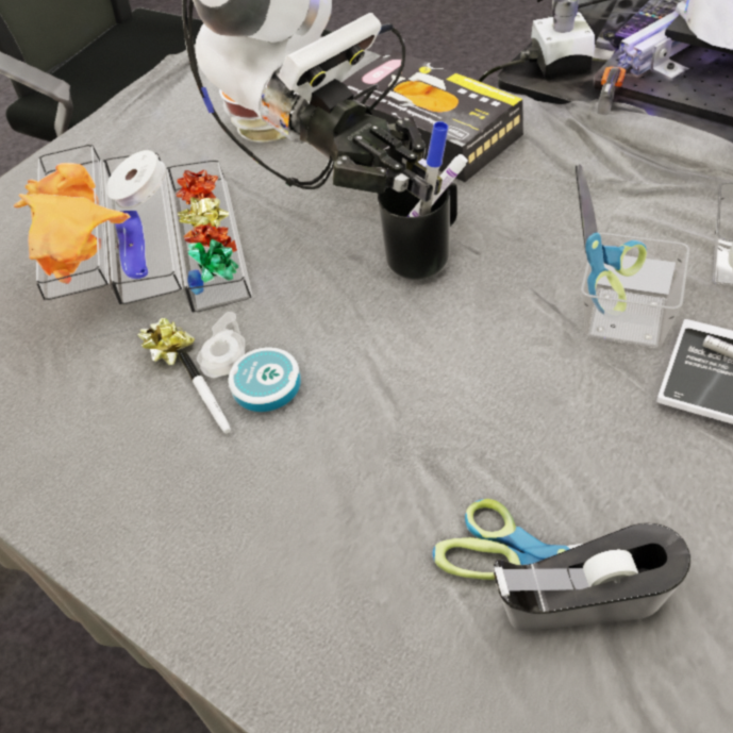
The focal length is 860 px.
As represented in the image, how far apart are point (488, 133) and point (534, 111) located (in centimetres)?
14.1

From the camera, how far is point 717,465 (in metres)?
0.832

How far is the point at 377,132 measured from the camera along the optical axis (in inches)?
37.89

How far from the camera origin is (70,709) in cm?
147.3

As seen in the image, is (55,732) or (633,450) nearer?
(633,450)

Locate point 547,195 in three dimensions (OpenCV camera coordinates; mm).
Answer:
(235, -223, 1116)

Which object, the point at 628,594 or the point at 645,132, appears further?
the point at 645,132

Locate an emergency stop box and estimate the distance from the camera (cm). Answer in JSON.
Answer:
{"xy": [555, 51], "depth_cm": 125.2}

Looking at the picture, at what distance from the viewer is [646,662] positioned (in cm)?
71.9

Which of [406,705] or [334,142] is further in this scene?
[334,142]

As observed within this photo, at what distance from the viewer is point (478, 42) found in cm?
273.2

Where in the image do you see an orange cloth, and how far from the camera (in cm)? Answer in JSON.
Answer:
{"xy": [59, 211], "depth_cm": 97.9}

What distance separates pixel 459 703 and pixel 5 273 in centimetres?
80.1

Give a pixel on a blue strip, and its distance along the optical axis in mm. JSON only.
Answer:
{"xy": [133, 230], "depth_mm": 1071}

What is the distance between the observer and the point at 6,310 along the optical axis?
108.0 centimetres

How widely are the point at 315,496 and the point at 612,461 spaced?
11.65 inches

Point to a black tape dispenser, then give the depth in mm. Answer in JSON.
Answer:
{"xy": [661, 571], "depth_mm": 704}

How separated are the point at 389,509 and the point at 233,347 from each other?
0.269 meters

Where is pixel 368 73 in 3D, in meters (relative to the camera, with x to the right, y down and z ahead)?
(0.003, -0.425, 1.242)

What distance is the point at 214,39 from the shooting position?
1012mm

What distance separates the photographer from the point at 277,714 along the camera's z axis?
0.721 meters
